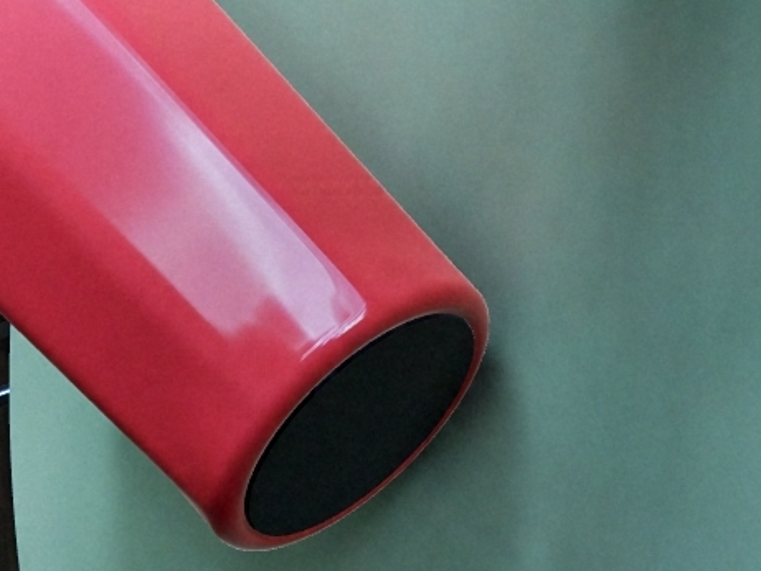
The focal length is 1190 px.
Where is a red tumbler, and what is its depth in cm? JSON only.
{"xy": [136, 259], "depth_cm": 20.4}
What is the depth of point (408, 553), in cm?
27.1
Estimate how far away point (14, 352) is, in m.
0.386
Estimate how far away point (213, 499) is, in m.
0.204
